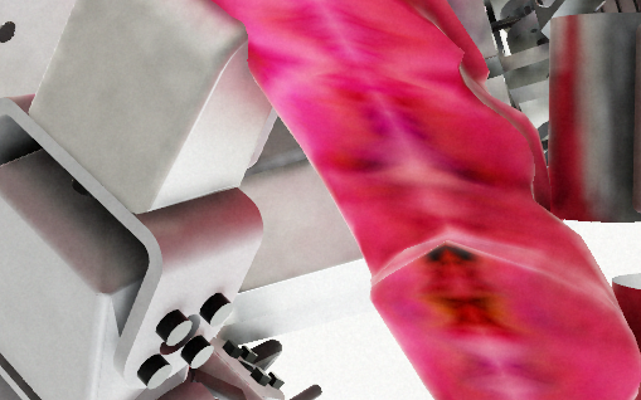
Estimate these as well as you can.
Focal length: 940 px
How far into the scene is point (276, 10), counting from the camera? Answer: Approx. 9.3 cm
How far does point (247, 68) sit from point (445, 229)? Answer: Approx. 2.7 cm
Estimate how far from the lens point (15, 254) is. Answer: Approx. 11.4 cm
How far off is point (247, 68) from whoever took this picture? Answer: Approx. 9.8 cm
